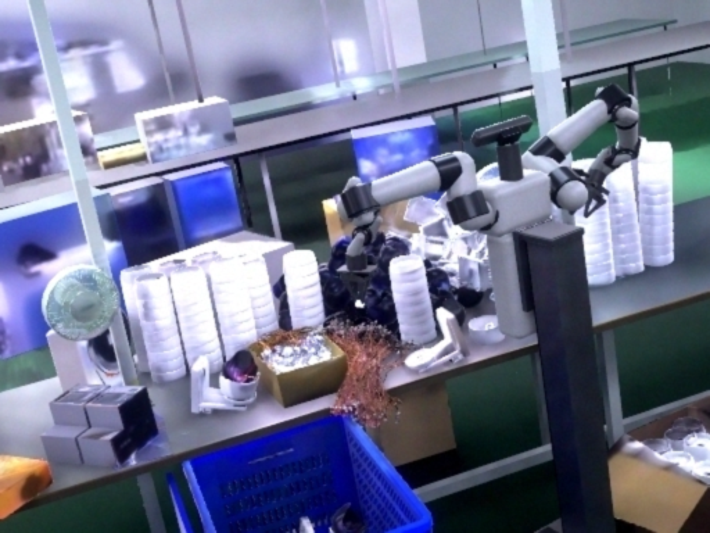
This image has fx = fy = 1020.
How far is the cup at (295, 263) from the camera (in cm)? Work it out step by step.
Physical size ≈ 10.7 cm
Edges: (282, 263), (317, 263)
Size in the image = 317 - 282 = 35 px
Distance from the camera = focal length × physical size / size in the image = 1020 × 10.7 / 35 = 311.8 cm
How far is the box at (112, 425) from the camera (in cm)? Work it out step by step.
Physical size ≈ 28.3 cm
Edges: (54, 423), (157, 427)
Size in the image = √((157 - 54)² + (427 - 423)²) = 103 px
Distance from the camera = focal length × physical size / size in the image = 1020 × 28.3 / 103 = 280.3 cm
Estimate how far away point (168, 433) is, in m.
2.803
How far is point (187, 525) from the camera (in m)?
2.463
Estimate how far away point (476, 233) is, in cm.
339.0
